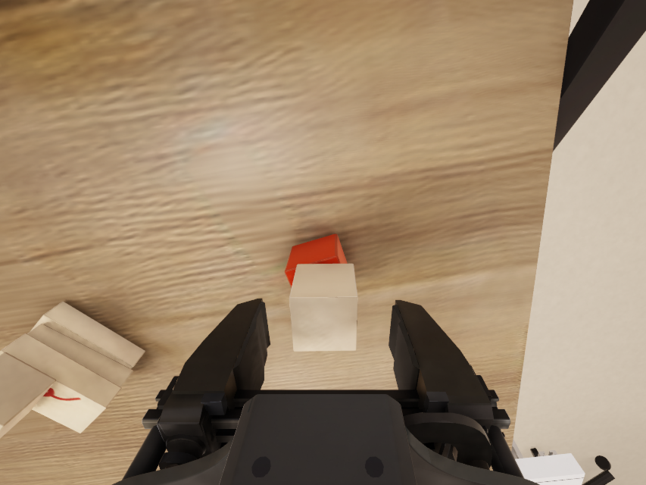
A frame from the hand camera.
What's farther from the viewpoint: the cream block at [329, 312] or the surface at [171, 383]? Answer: cream block at [329, 312]
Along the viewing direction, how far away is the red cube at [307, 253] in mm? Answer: 162
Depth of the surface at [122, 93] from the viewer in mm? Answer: 149
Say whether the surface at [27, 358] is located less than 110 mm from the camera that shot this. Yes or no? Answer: no
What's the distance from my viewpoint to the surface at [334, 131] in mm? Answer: 152
